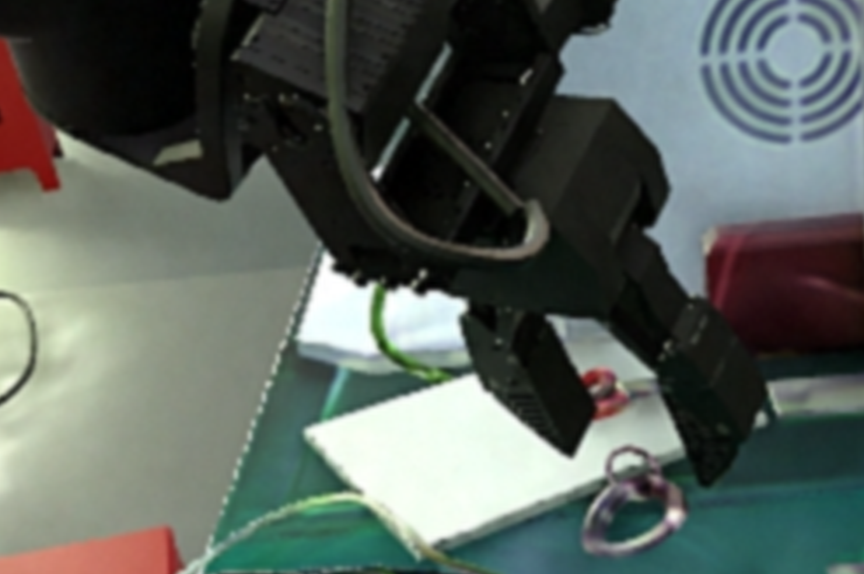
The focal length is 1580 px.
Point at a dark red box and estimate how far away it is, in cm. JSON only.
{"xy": [785, 278], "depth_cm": 79.1}
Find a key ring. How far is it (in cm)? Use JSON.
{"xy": [638, 491], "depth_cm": 68.8}
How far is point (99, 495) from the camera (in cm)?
253.9
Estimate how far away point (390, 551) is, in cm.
68.3
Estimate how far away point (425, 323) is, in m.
0.888
